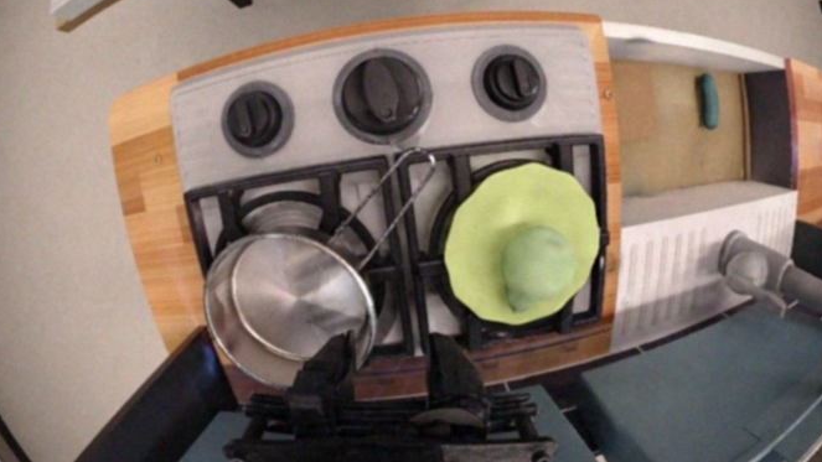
Is the green pear higher or lower than the gripper's aim point in the wrist camera, and by what distance? up 36 mm
gripper has to go left to reach the tap spout at (x=784, y=281)? Reply YES or NO. NO
Estimate the left/right move needed to align the gripper with the teal capsule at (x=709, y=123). right 372 mm
Nearest to the fingers out of the surface at (x=568, y=339) and the knob at (x=394, y=92)? the knob at (x=394, y=92)
Compute the up-down displacement of the teal capsule from the gripper's pointing axis in the gripper's own frame. up 144 mm
How far away from the viewer does the tap spout at (x=784, y=281) sit? about 154 mm
My hand camera: how far up or down to the tap spout at (x=784, y=281) from my aim? up 7 mm
What is the two-direction offset between the gripper axis and the surface at (x=277, y=180)? left 67 mm and up 70 mm
